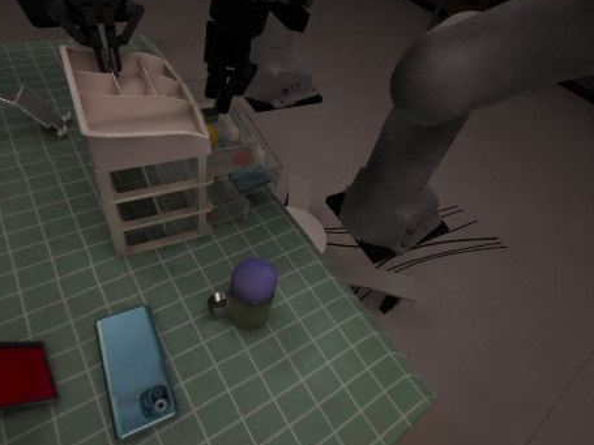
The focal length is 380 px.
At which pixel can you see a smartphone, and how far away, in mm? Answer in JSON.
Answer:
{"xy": [146, 386], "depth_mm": 486}

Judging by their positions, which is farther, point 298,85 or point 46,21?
point 46,21

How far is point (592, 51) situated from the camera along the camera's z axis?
0.38 meters

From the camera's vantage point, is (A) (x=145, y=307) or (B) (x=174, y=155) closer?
(B) (x=174, y=155)

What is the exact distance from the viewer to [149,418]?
46.3cm

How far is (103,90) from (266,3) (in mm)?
270

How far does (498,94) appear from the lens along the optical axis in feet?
1.46

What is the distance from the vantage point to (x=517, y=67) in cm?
41.6

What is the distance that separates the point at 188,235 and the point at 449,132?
1.504 feet

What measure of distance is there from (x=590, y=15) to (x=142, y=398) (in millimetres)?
655

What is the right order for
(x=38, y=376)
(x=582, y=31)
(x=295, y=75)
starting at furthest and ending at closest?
(x=295, y=75)
(x=38, y=376)
(x=582, y=31)

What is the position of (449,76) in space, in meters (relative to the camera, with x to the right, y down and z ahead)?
(0.171, -0.164, 0.415)

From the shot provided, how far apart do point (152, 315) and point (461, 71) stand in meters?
0.52

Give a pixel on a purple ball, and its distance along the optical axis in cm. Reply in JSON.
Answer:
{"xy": [252, 276], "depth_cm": 49.9}

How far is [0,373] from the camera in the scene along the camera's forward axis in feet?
1.42

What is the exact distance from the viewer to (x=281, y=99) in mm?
975

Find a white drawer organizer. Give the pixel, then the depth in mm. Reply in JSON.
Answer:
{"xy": [176, 152], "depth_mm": 504}

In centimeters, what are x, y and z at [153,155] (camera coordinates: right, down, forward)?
(-18.7, -8.7, 49.1)

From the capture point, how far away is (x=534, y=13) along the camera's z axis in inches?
15.63

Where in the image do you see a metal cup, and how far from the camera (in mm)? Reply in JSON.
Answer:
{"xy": [246, 320], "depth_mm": 547}

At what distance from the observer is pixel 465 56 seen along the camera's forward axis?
1.358ft
